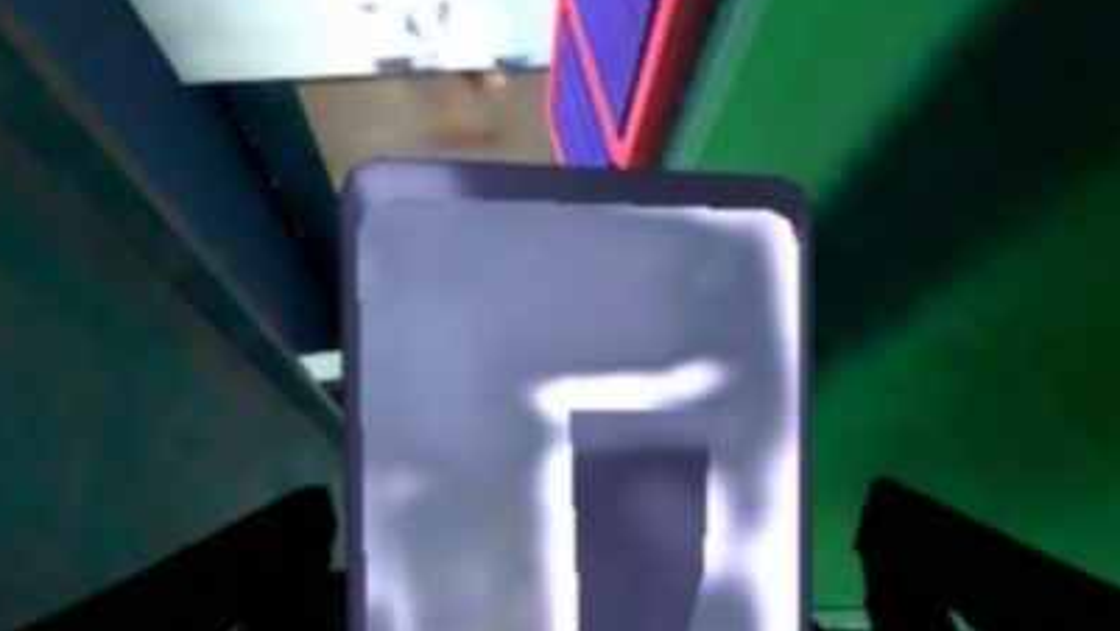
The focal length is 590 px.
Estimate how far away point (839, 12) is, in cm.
31.5
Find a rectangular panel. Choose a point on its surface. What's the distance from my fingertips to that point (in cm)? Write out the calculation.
Where the fingertips would meet: pixel (594, 515), depth ~ 10.0 cm
Rectangular panel: pixel (554, 467), depth ~ 10.4 cm
Ahead = object depth - fingertip depth = 10.4 - 10.0 = 0.4 cm
Right of the fingertips ~ -0.7 cm
Down from the fingertips ~ -0.7 cm
Distance = sqrt(ahead**2 + right**2 + down**2) = sqrt(0.4**2 + (-0.7)**2 + (-0.7)**2) = 1.1 cm
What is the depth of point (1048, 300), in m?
0.232
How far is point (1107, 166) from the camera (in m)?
0.204
